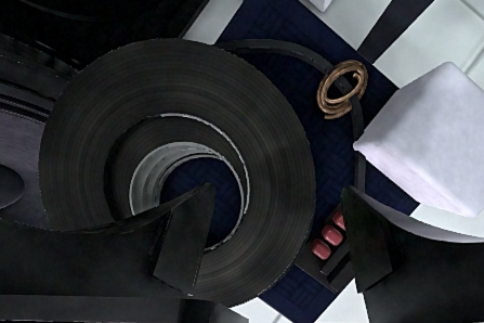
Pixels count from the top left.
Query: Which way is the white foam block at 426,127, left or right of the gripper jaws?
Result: Right.
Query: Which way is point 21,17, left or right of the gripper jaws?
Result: Left.
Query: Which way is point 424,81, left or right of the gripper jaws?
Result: Right.
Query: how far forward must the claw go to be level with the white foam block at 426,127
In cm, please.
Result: 3.3cm.
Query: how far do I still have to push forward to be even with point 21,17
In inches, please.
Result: 10.1in.
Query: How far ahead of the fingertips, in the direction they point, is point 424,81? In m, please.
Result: 0.062m.
